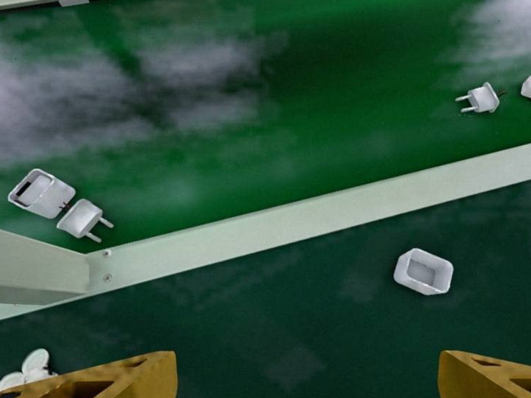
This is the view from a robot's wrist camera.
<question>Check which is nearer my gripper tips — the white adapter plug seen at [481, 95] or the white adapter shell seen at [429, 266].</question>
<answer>white adapter shell</answer>
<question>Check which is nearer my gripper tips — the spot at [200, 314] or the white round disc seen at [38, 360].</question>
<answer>spot at [200, 314]</answer>
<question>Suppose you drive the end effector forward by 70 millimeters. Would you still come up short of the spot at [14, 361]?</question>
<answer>yes</answer>
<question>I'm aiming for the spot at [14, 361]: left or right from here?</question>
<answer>left</answer>
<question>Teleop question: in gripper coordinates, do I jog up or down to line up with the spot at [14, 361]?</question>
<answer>down</answer>
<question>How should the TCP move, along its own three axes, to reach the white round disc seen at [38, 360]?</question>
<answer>left 224 millimeters; down 118 millimeters; forward 141 millimeters</answer>
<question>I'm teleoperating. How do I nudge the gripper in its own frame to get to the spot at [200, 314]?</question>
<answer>left 91 millimeters; down 89 millimeters; forward 164 millimeters</answer>
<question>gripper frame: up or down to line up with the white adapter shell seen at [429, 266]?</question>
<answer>down</answer>
